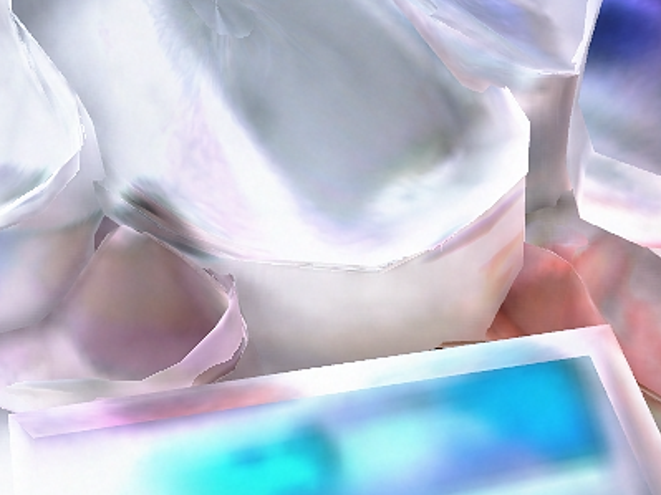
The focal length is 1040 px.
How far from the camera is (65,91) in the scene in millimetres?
169

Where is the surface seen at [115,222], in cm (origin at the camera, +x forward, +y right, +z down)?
(17.1, -3.5, -0.4)

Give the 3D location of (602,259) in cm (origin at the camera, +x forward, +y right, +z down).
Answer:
(18.1, 4.8, 0.2)

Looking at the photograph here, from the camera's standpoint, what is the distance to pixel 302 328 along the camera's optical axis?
16.8 cm

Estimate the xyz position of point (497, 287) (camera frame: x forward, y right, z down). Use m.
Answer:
(0.172, 0.028, 0.007)

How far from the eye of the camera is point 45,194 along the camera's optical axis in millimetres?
153

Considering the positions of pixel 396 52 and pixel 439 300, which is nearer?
pixel 439 300

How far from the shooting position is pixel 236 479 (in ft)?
0.42

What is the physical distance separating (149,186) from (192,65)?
2.8cm

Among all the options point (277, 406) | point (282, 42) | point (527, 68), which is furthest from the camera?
point (282, 42)

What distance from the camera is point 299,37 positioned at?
19.2 cm

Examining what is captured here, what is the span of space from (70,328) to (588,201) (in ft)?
0.27

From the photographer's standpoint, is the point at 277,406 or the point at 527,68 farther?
the point at 527,68

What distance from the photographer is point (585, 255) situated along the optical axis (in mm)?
177

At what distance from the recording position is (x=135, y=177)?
17.2 centimetres

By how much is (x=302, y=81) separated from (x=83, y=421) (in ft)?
0.25

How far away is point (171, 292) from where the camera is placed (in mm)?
158

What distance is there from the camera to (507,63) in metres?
0.17

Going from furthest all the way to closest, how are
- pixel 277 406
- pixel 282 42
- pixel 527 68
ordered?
pixel 282 42, pixel 527 68, pixel 277 406

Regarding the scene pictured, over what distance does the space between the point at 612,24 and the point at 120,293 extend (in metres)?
0.09
